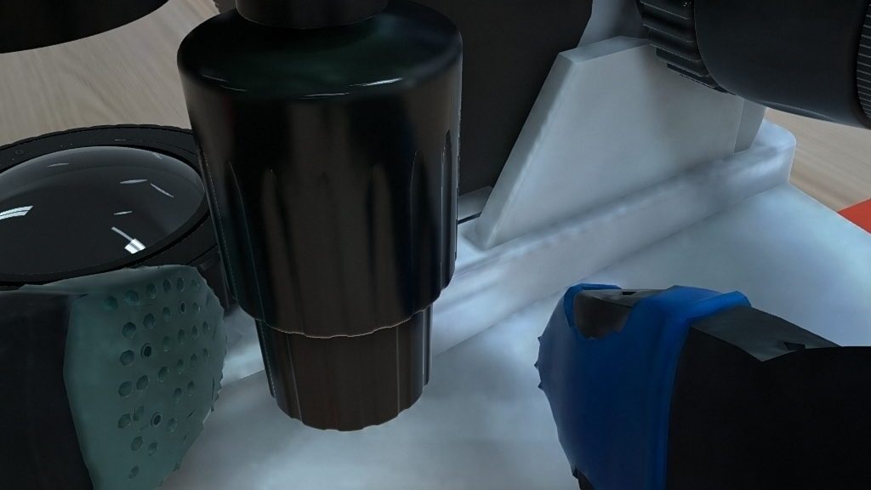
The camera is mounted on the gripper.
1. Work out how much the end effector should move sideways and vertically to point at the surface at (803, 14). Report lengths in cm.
right 6.3 cm; up 4.0 cm
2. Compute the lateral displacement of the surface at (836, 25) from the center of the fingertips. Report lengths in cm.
right 6.7 cm
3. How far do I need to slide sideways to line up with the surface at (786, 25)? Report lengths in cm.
right 6.2 cm
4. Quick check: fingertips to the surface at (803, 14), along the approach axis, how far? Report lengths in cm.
approximately 2.2 cm
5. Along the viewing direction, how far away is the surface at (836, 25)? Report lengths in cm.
approximately 11.8 cm
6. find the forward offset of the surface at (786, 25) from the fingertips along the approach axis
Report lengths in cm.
approximately 2.4 cm
